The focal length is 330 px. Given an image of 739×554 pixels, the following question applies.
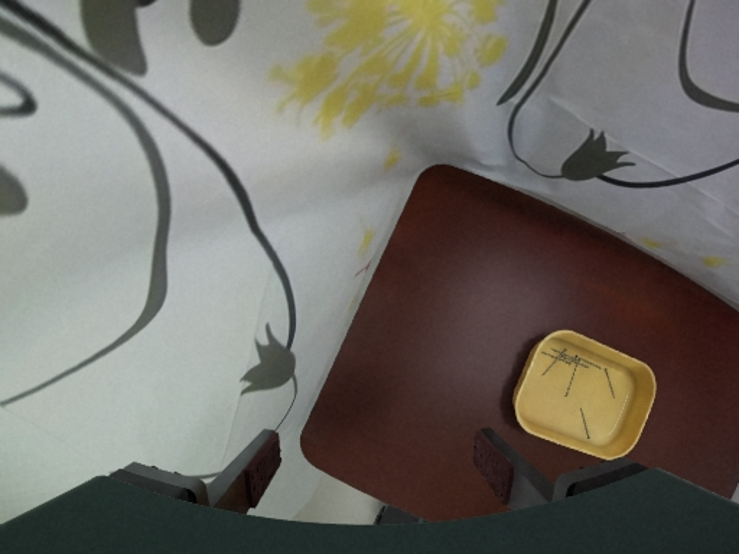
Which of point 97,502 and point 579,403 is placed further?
point 579,403

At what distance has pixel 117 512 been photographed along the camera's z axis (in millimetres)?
40

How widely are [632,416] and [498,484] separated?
0.522 metres

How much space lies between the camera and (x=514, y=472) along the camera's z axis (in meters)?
0.092

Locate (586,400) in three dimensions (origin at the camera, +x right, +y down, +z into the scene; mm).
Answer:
(366, 208, 448)

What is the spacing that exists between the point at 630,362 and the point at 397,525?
0.553 meters

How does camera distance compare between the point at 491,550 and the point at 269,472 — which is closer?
the point at 491,550

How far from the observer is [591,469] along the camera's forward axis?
0.213 feet

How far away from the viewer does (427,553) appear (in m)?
0.042

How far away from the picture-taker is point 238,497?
85 mm

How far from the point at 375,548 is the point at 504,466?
0.073 m

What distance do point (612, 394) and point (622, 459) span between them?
52.8cm

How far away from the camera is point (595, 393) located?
0.447 metres

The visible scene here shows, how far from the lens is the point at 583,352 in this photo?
1.521ft

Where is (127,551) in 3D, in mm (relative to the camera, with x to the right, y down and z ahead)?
(-41, 46, 31)

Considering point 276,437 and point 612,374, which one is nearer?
point 276,437

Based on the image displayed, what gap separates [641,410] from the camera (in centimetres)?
38.5
